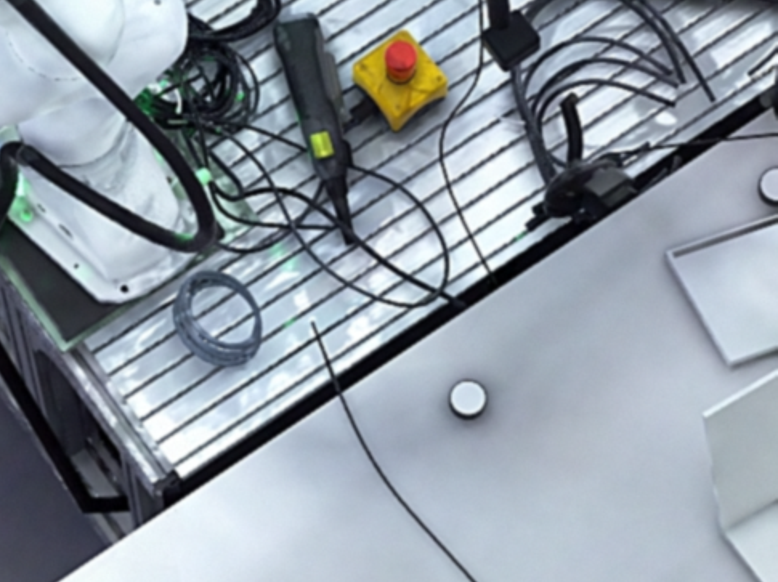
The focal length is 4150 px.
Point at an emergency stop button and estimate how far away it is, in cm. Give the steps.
Pixel: (403, 92)
Edge pixels: (351, 115), (430, 59)
Apparent size = √((430 - 351)² + (115 - 59)²) = 97 px
True size ≈ 10.2 cm
Distance from the camera = focal length · true size / apparent size = 4150 · 10.2 / 97 = 436.4 cm
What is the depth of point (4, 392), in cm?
496.1
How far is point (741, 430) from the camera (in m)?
4.00
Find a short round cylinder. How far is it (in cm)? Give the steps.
Pixel: (469, 403)
Edge pixels: (468, 379), (468, 420)
Apparent size = 420 - 379 = 41 px
True size ≈ 4.1 cm
Distance from the camera = focal length · true size / apparent size = 4150 · 4.1 / 41 = 415.0 cm
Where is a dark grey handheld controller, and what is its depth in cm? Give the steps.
Pixel: (328, 146)
Edge pixels: (292, 14), (349, 192)
Apparent size = √((349 - 292)² + (192 - 14)²) = 187 px
True size ≈ 20.4 cm
Distance from the camera = focal length · true size / apparent size = 4150 · 20.4 / 187 = 452.7 cm
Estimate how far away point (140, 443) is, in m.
4.31
